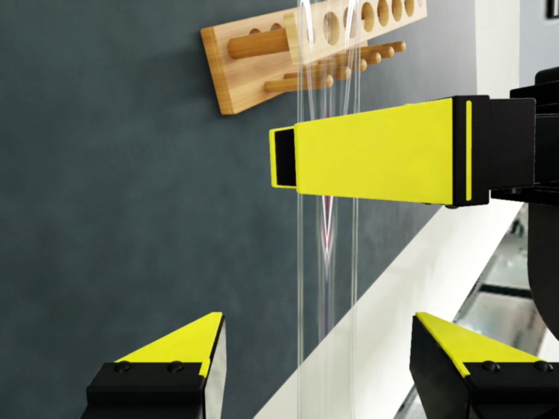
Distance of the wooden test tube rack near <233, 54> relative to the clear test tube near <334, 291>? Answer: 26.7 centimeters
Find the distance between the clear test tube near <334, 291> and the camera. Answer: 13.5 centimeters
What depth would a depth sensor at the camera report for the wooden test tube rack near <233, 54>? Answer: 35.6 centimeters
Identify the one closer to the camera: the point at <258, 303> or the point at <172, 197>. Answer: the point at <172, 197>
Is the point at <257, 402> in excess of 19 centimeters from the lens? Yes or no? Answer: yes
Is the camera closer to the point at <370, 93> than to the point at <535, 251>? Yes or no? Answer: no
